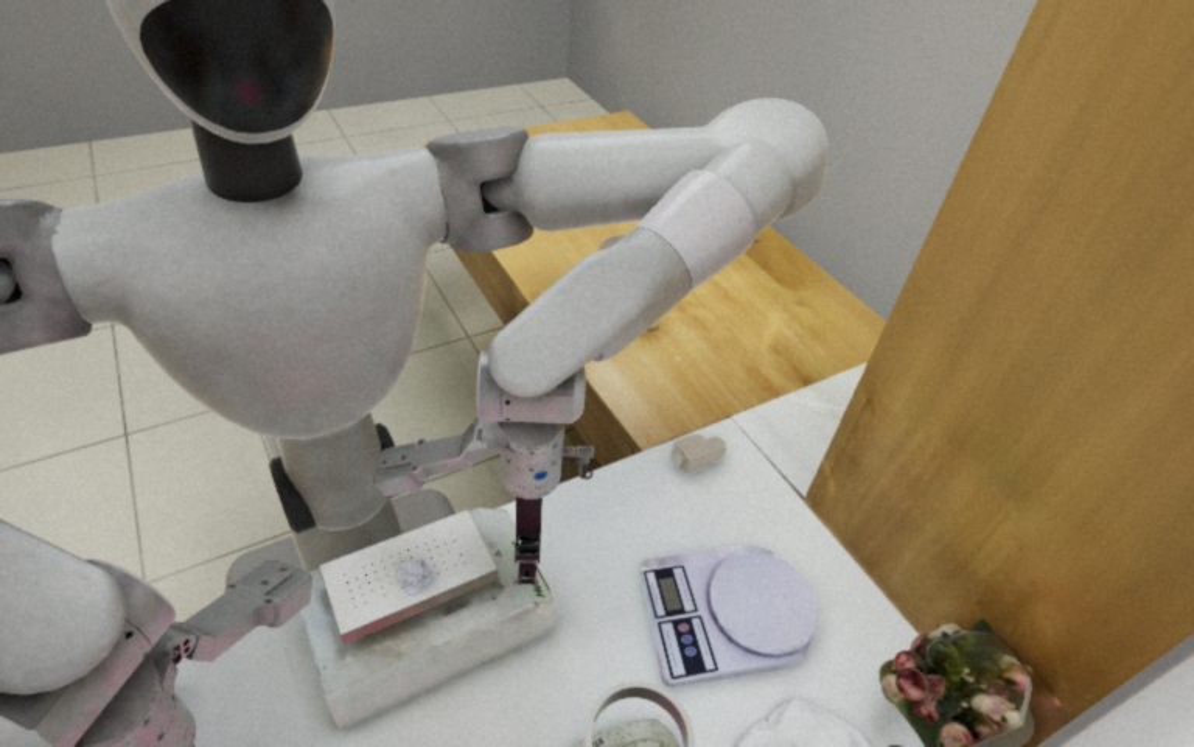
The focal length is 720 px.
Input: Estimate depth: the lilac kitchen scale. [cm] Answer in a sentence.
Output: It's 90.1 centimeters away.
Input: What's the camera's distance to the hot plate in cm? Tell me briefly.
Output: Close to 82.7 centimeters.
Input: From this photo, how wide is the lilac kitchen scale in cm? Tell me briefly.
Output: About 21.6 centimeters, judging by the image.
Input: From where this photo was taken, how far away is the grey microscope stand in cm? Tell me briefly.
Output: 80.9 centimeters or so.
